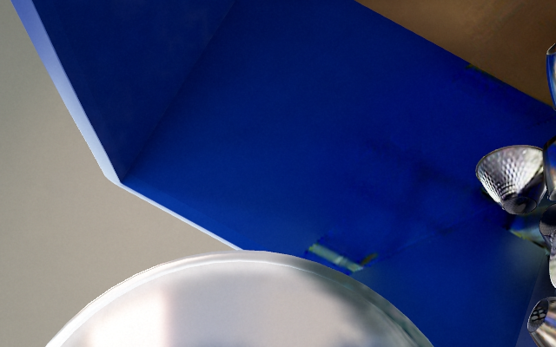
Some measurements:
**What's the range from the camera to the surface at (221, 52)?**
0.671 metres

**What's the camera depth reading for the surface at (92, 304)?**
0.100 metres

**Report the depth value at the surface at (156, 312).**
0.082 metres

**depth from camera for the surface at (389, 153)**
0.663 metres

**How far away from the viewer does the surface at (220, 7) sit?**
0.646 metres

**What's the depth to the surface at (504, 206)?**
0.641 metres

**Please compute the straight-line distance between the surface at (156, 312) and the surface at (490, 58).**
0.649 metres

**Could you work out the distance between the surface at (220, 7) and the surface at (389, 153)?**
0.229 metres

